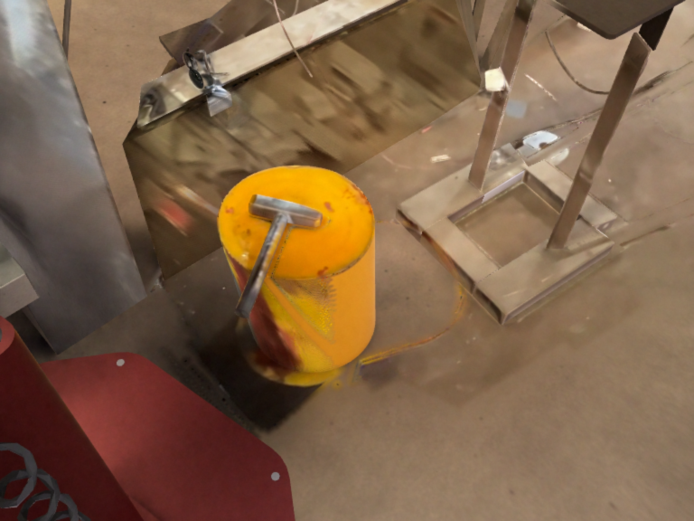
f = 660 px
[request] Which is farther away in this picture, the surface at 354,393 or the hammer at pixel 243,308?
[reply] The surface at 354,393.
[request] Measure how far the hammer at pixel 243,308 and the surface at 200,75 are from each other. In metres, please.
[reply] About 0.49 meters.
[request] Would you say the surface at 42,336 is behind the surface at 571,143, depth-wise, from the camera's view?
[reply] No.
